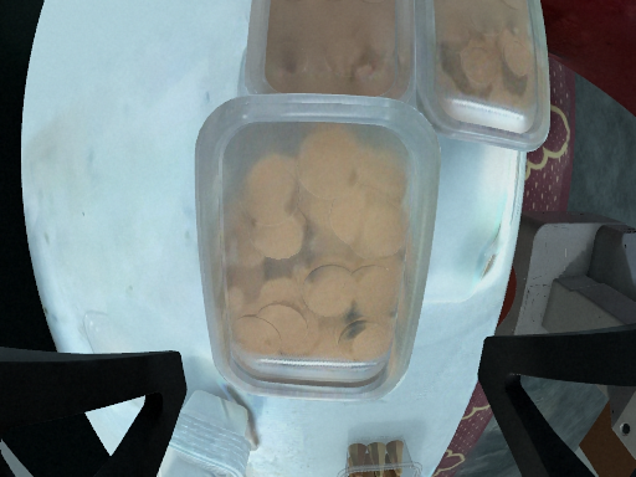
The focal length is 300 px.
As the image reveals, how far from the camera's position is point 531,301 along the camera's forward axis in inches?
27.27

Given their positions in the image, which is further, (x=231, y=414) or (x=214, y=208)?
(x=231, y=414)

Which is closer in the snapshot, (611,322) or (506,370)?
(506,370)

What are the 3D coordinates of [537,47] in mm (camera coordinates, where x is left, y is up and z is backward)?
(-119, 104, -106)

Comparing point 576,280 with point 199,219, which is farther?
point 576,280

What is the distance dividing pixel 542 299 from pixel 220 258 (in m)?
0.931

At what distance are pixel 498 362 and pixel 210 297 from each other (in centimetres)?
9.4

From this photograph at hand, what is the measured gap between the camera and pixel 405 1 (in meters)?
0.105

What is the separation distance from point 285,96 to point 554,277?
36.78 inches

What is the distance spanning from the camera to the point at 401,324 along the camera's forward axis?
0.098 metres

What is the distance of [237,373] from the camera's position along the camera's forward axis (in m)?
0.110

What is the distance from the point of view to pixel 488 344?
0.072 metres

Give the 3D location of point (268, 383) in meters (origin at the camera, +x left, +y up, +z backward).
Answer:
(0.020, -0.060, -0.112)

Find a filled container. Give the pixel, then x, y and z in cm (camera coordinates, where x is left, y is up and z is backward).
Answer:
(333, 195), at (-0.5, 1.3, -9.1)

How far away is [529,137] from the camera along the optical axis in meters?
0.118

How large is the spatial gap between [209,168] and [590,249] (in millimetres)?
1037

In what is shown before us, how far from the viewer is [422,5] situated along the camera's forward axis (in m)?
0.107

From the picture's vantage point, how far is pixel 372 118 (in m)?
0.080
